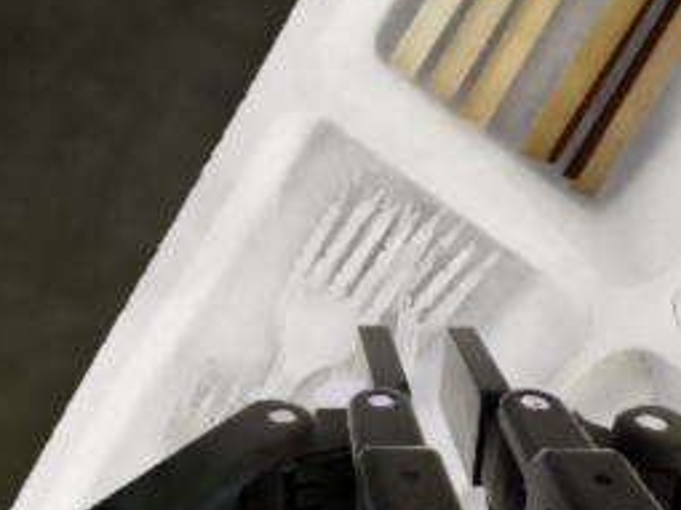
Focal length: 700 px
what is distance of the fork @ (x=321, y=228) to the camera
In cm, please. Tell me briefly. Depth: 20.1 cm.
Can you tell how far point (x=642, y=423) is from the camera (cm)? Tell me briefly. Estimated at 12.0 cm.
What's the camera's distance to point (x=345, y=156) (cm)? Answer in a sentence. The depth is 20.2 cm.
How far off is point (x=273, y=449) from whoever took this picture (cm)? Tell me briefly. Estimated at 10.8 cm.
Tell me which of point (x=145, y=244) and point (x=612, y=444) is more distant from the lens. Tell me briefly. Point (x=145, y=244), by depth.
